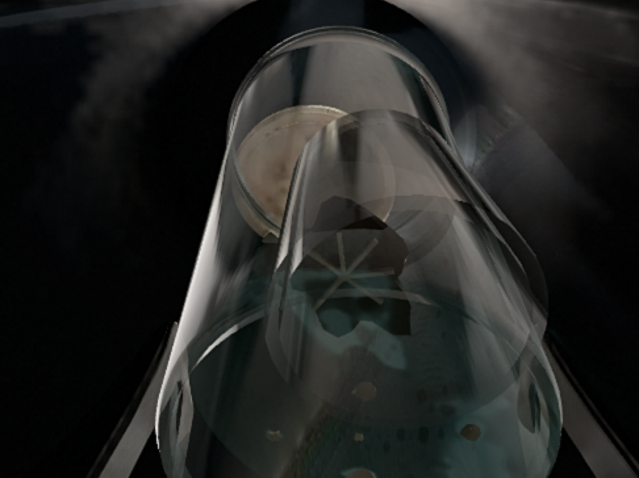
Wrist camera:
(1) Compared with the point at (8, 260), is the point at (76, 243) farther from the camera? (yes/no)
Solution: Yes
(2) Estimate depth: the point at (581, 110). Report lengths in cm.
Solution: I'd say 14.7 cm.
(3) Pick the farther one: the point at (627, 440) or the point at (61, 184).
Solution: Probably the point at (61, 184).
